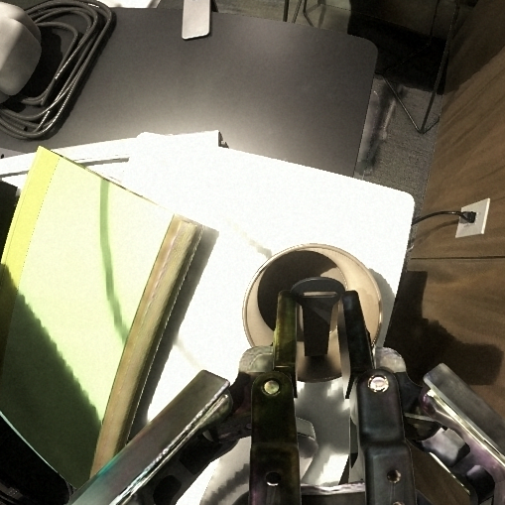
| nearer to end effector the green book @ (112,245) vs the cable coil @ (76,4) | The green book |
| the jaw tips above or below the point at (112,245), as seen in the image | Below |
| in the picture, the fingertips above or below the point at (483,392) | Above |
